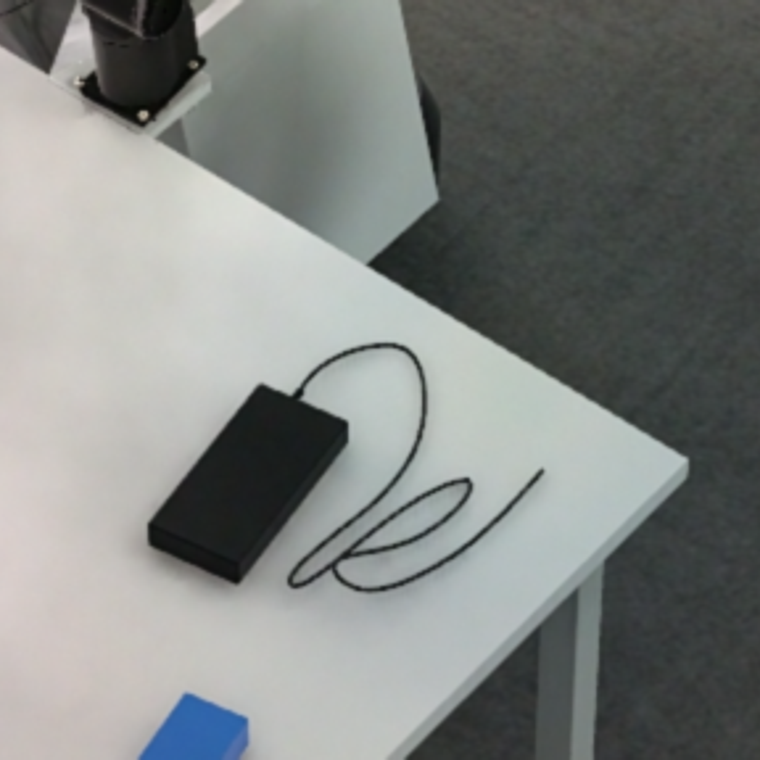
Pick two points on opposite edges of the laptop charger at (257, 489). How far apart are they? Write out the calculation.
Real size: about 9.5 cm
Endpoints: (206, 450), (292, 516)
Apparent size = sqrt((292 - 206)^2 + (516 - 450)^2) = 108 px
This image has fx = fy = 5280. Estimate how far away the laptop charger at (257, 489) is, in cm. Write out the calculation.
Depth = focal length * real size / apparent size = 5280 * 9.5 / 108 = 464.4 cm
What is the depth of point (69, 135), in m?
4.786
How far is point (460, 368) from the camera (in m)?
4.609
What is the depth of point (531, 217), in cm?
576.2
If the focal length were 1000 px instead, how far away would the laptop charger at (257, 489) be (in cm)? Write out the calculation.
Depth = focal length * real size / apparent size = 1000 * 9.5 / 108 = 88.0 cm
